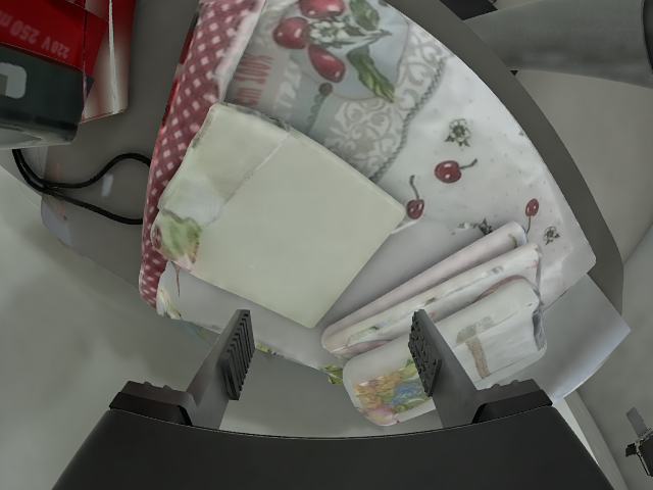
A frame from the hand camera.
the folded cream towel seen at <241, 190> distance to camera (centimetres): 19
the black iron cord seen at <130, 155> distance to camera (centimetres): 21
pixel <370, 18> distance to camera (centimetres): 15
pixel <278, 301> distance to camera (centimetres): 24
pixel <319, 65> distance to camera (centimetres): 16
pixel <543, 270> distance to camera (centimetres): 26
